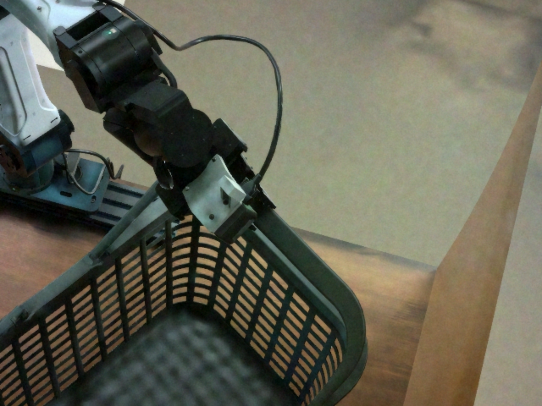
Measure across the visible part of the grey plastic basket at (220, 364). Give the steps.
True size: about 34.1 cm
Opposite edges: (36, 292), (353, 292)
Apparent size = 353 - 36 = 317 px
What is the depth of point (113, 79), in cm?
151.7
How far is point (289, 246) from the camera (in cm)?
165.5
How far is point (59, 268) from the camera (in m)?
2.006
